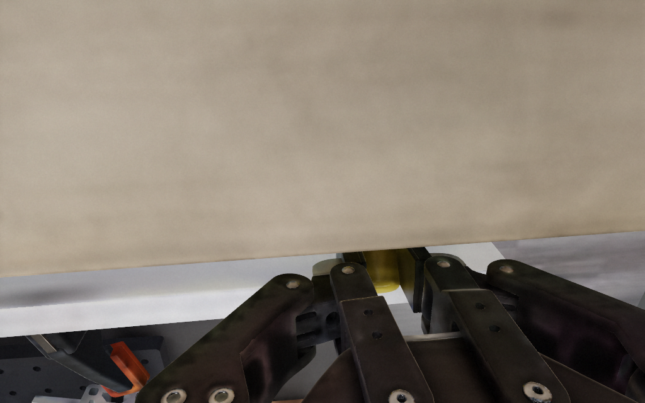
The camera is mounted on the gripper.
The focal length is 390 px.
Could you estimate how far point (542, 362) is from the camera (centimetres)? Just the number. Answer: 8.0
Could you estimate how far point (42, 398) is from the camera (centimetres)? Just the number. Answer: 29.7
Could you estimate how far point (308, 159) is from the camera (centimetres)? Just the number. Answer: 9.4
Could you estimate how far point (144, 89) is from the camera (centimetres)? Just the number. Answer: 8.3
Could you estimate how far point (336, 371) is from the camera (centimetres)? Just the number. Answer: 8.7
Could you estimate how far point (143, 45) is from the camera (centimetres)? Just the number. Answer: 7.8
